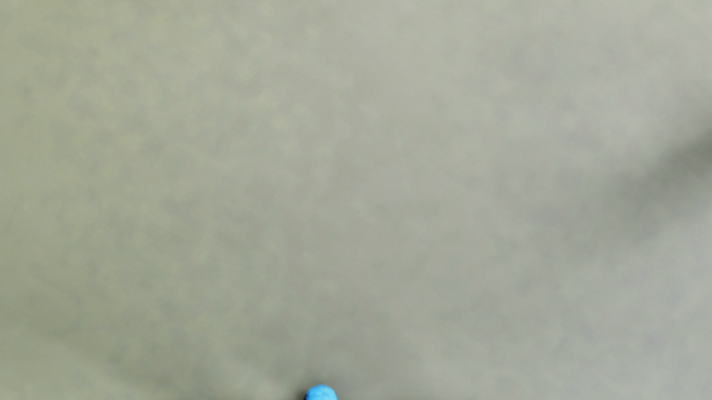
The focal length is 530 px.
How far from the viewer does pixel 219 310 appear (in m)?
0.118

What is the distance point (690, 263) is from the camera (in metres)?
0.120

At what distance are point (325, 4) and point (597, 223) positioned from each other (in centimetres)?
7.7

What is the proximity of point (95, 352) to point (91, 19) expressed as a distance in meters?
0.074

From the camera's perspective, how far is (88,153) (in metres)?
0.116

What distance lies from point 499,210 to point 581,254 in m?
0.021

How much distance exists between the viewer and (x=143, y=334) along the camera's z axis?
0.387 feet

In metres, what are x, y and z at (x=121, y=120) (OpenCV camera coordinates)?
(-0.052, -0.017, 0.116)

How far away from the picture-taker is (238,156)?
0.117 metres

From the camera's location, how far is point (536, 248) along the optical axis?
0.119m

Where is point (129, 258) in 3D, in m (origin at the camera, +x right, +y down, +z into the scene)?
(-0.051, 0.013, 0.117)

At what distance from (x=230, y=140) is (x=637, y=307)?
0.325 feet

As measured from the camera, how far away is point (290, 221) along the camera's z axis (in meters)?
0.118

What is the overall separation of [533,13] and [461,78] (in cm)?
2.1

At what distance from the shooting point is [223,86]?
116mm

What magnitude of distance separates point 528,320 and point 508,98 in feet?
0.164

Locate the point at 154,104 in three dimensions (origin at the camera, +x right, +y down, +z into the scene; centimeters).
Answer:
(-4.4, -2.1, 11.6)

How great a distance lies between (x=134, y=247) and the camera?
0.385ft
